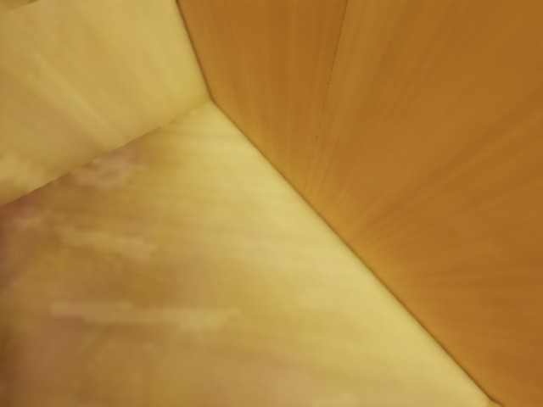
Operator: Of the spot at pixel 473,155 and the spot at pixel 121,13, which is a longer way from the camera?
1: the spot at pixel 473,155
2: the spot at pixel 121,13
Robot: 2
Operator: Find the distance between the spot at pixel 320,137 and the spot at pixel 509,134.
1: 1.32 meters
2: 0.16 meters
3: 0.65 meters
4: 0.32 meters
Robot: 2
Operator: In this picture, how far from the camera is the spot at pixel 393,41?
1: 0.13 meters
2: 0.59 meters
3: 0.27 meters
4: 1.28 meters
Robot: 1
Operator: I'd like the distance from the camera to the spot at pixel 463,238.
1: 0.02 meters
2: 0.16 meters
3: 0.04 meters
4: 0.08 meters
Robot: 2
